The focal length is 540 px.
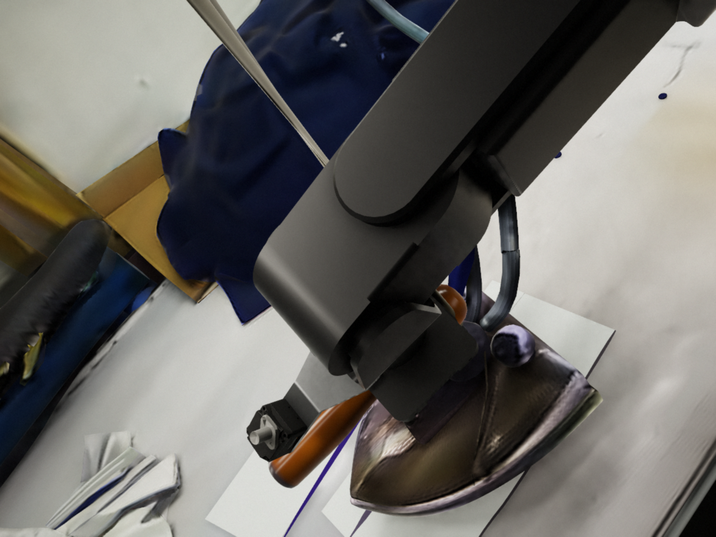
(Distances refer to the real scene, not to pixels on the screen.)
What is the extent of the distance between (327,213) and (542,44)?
10.3 centimetres

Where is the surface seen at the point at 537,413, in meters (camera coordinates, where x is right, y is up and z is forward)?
(0.131, -0.105, 0.389)

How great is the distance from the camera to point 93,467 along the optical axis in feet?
2.22

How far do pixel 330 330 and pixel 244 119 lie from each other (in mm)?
590

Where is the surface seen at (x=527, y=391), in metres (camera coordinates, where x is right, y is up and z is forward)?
(0.125, -0.091, 0.396)

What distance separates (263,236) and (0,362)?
1.377 ft

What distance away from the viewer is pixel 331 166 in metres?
0.23

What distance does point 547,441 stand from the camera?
397 mm

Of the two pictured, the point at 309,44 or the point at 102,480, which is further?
the point at 309,44

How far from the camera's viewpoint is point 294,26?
78.6 centimetres

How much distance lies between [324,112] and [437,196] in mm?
538

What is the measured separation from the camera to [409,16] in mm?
747

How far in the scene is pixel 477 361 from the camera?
1.350 ft

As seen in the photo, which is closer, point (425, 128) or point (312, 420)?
point (425, 128)

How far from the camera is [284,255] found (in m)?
0.23

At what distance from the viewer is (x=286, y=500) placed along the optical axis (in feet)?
1.80

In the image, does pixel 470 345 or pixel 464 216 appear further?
pixel 470 345
